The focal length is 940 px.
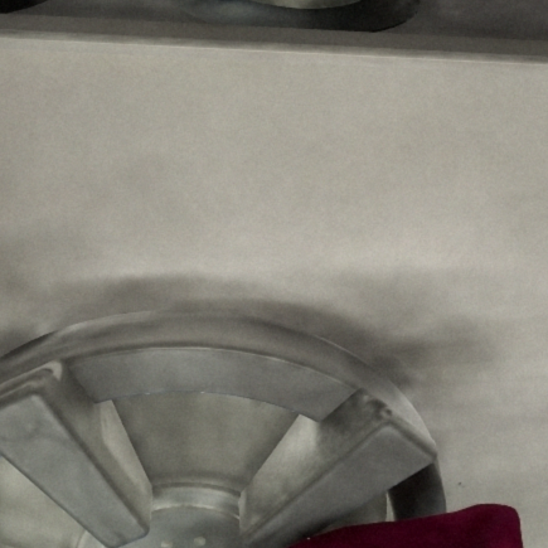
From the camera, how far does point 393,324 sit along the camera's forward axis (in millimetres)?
207

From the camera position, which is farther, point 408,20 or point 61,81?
point 408,20

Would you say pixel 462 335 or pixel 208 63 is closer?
pixel 208 63

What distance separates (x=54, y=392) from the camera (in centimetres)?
18.4

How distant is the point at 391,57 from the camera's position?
173mm

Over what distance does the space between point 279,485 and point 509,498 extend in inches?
2.78

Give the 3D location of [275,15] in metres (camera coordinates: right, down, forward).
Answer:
(0.000, -0.053, 0.197)

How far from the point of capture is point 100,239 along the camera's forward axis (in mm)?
191

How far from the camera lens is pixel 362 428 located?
19.2 centimetres

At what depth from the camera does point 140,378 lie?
196mm

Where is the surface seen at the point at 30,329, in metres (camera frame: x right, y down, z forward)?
(-0.052, 0.012, 0.202)

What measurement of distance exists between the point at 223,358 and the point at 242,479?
36mm

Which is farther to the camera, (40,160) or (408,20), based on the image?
(408,20)

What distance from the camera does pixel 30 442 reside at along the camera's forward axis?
0.186 meters

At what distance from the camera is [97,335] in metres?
0.197

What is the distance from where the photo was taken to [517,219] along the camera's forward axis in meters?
0.193

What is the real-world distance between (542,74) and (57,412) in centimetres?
11.3

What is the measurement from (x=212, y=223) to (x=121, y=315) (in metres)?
0.030

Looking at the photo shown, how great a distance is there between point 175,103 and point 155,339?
4.9 centimetres

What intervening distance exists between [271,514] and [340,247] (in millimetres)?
60

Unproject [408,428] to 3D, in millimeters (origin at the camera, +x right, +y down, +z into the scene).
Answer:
(28, 32, 191)
